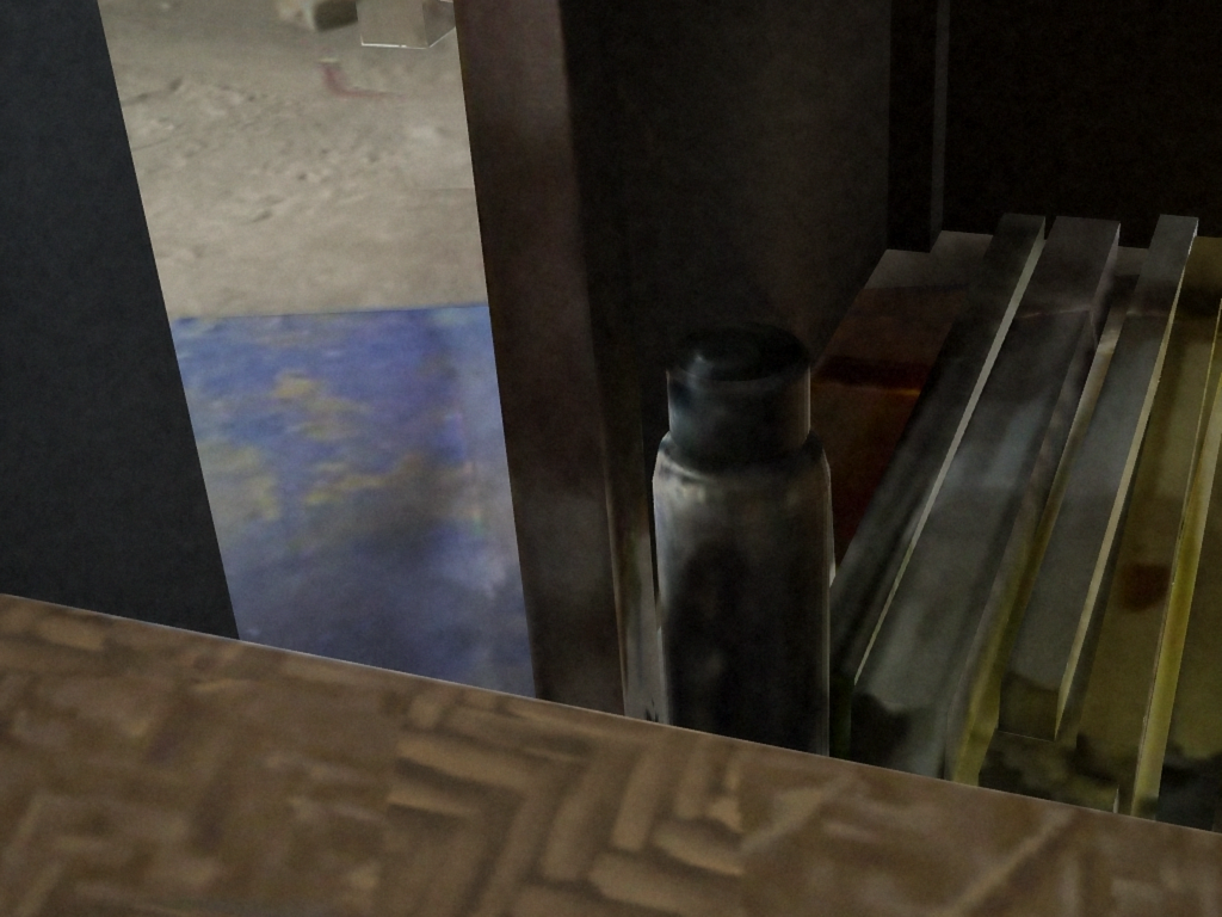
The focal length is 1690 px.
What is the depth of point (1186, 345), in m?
1.056
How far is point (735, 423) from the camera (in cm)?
64.5
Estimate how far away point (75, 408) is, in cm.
54.6
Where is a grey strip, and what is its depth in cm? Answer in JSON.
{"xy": [964, 525], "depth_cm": 87.2}
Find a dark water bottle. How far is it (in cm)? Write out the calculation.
Pixel: (772, 553)
Opposite edges: (658, 591), (829, 591)
Apparent size = 829 - 658 = 171 px
True size: about 7.0 cm
Distance from the camera = focal length * true size / apparent size = 1690 * 7.0 / 171 = 69.2 cm
